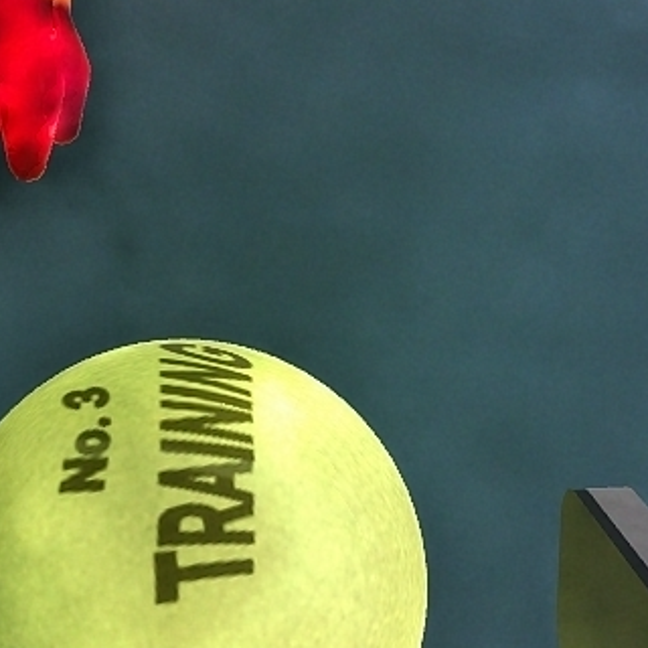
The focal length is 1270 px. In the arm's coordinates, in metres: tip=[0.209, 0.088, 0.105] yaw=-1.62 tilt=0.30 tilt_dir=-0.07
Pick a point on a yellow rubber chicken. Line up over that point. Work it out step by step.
Yellow rubber chicken: at (41, 67)
Spot straight below the gripper: (195, 506)
Error right in the picture ≈ -0.021 m
Error up in the picture ≈ 0.068 m
Picture right, in the arm's axes = (cos(yaw), sin(yaw)) = (cos(-1.62), sin(-1.62)) = (-0.049, -0.999)
Picture up, in the arm's axes = (-sin(yaw), cos(yaw)) = (0.999, -0.049)
Move = error right · picture right + error up · picture up = -0.021 · (-0.049, -0.999) + 0.068 · (0.999, -0.049) = (0.069, 0.018) m
New position = tip + move = (0.209, 0.088) + (0.069, 0.018) = (0.278, 0.106) m
Length of the move = √(0.069² + 0.018²) = 0.071 m
Lined up before the move (within 0.02 m)? 0.071 ≥ 0.02, so no
